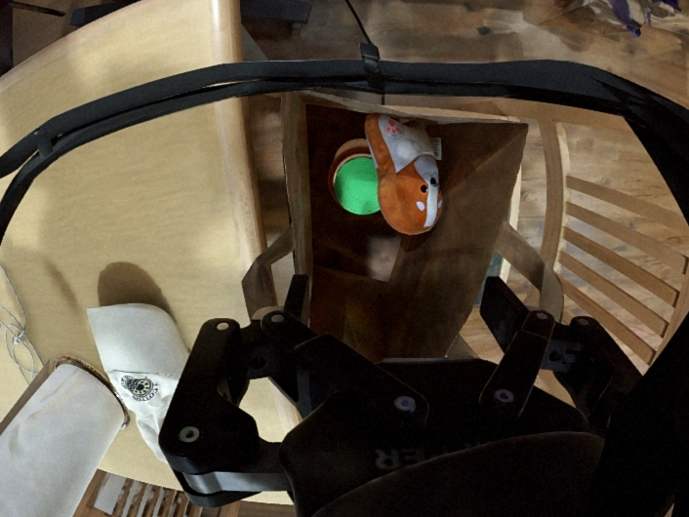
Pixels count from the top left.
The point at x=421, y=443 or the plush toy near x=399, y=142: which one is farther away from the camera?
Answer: the plush toy near x=399, y=142
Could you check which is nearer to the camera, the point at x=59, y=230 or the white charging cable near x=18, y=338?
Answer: the point at x=59, y=230
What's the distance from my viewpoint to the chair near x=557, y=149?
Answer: around 0.46 m
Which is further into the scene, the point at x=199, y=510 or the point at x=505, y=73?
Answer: the point at x=199, y=510
